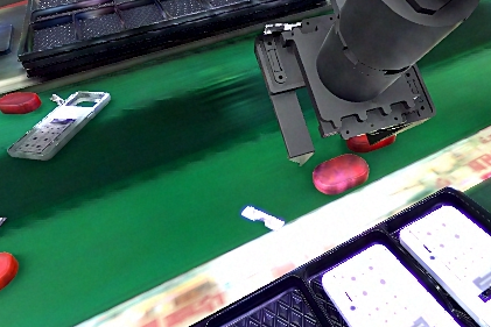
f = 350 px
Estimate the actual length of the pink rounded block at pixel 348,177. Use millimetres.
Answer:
Looks like 58 millimeters.
